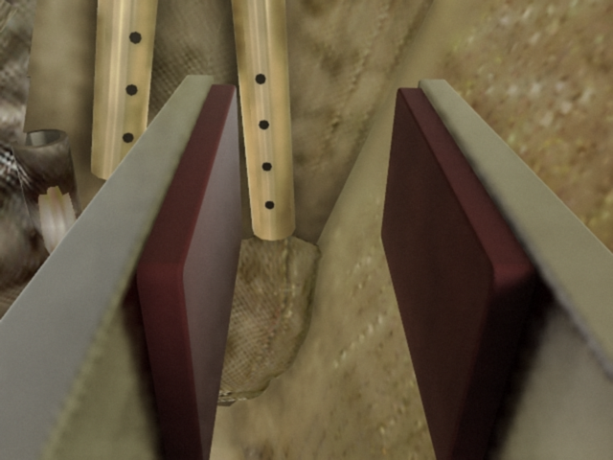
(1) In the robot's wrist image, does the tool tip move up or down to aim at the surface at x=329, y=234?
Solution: Shift down.
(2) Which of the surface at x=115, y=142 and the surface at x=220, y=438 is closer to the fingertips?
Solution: The surface at x=115, y=142 is closer.
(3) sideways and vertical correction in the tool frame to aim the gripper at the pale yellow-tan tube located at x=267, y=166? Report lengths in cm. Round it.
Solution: It's 1 cm to the left and 4 cm down in the gripper's frame.
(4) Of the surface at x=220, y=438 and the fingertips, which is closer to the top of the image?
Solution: The fingertips are closer to the top edge than the surface at x=220, y=438.
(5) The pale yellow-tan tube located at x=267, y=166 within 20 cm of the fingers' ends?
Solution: yes
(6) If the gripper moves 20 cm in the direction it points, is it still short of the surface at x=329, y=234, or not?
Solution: no
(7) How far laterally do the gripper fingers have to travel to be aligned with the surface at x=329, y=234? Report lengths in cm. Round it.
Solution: Roughly 1 cm to the right.
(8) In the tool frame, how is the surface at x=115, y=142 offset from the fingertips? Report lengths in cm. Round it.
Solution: In the gripper's own frame, the offset from the fingertips to the surface at x=115, y=142 is 5 cm to the left, 3 cm down and 8 cm forward.
